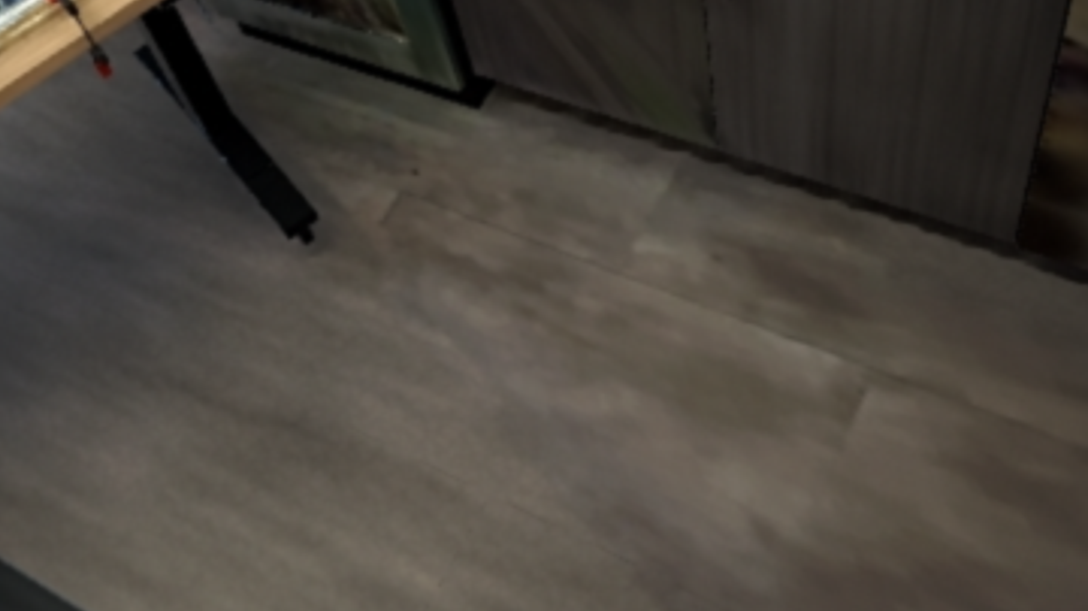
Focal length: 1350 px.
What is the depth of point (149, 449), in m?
2.38
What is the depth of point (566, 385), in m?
2.27
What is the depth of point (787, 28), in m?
2.00
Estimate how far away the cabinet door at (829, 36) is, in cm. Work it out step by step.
True span ~ 49.2 cm
Edge pixels: (707, 12), (1051, 81)
Span in the image = sqrt((1051 - 707)**2 + (81 - 12)**2) = 351 px
Distance = focal length * true span / span in the image = 1350 * 49.2 / 351 = 189.2 cm
